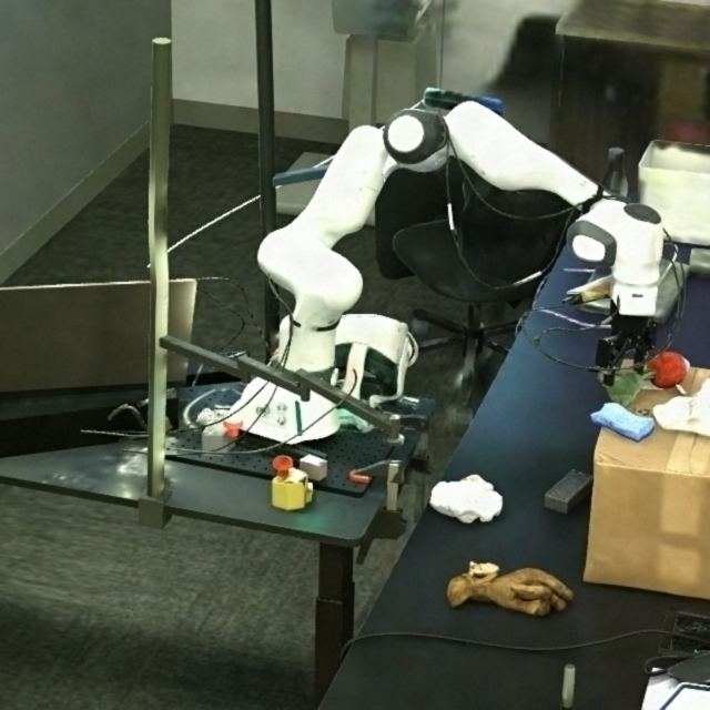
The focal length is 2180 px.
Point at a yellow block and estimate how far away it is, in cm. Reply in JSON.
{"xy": [294, 490], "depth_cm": 416.5}
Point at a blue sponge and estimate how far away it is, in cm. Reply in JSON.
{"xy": [629, 423], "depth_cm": 416.0}
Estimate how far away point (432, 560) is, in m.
4.243
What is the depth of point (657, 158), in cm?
583.2
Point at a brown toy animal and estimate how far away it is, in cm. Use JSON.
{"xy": [478, 590], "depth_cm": 409.4}
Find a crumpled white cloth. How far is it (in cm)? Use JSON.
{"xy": [463, 495], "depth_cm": 434.0}
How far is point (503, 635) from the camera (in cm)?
401.5
